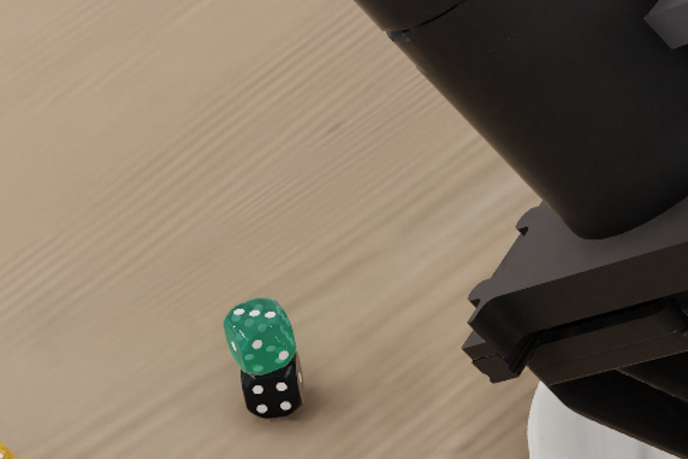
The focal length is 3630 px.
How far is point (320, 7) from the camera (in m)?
1.06
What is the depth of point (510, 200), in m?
0.96
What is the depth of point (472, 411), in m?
0.89
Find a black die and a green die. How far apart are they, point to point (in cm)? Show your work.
Black die: at (268, 394), depth ≈ 89.9 cm
Green die: at (261, 335), depth ≈ 88.8 cm
Offset in the image plane ≈ 1.5 cm
Depth offset = 89.9 - 88.8 = 1.1 cm
Total distance = √(offset in the image plane² + depth offset²) = √(1.5² + 1.1²) = 1.9 cm
